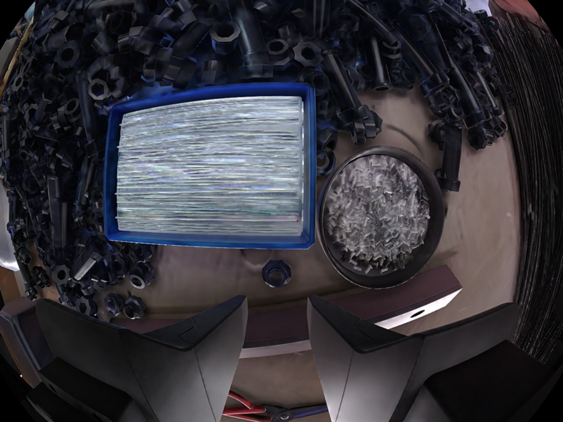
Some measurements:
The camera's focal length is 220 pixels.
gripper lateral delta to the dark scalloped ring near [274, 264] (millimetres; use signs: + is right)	-2
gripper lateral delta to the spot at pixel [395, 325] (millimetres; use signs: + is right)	86
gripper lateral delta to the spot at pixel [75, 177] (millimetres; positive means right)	-157
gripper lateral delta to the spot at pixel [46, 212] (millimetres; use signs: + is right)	-190
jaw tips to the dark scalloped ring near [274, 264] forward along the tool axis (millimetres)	39
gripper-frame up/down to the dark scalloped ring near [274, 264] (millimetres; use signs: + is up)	8
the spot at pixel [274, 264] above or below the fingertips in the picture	above
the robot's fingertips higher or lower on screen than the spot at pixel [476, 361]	higher
